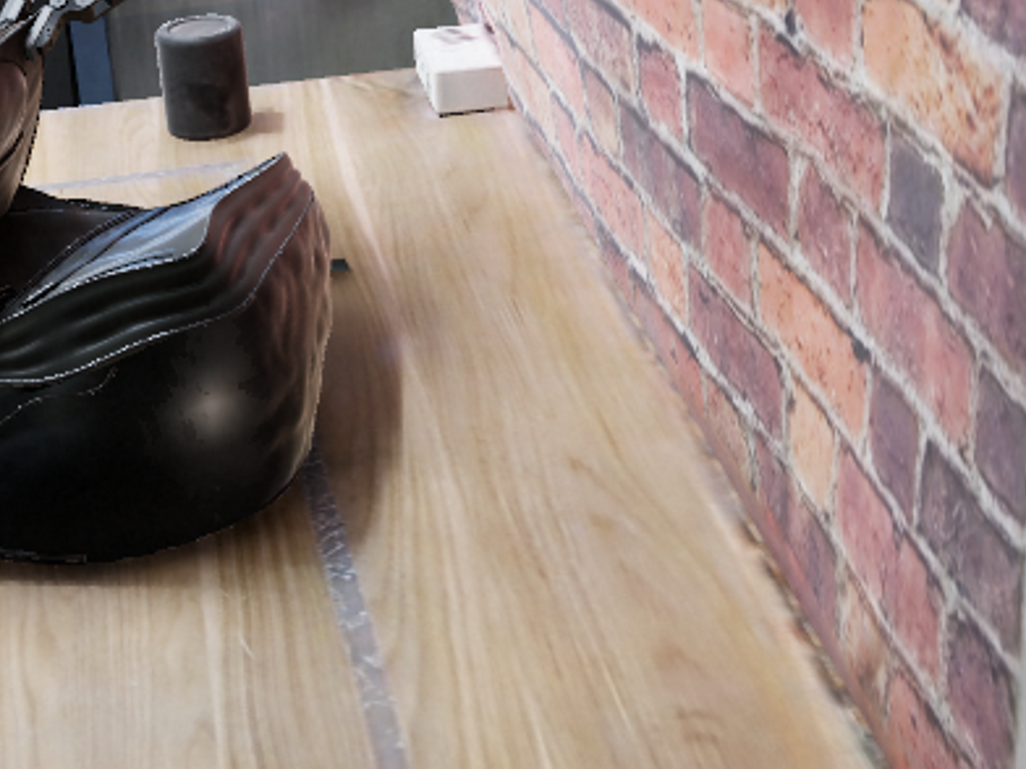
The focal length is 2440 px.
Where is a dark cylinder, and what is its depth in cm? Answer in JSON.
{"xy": [189, 74], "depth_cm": 230.1}
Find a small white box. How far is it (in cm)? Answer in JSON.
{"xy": [456, 85], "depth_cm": 232.0}
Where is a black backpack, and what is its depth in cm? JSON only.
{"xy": [132, 414], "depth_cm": 154.6}
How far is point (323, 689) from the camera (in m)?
1.42
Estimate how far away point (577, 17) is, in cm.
189.2
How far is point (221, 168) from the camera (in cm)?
225.4
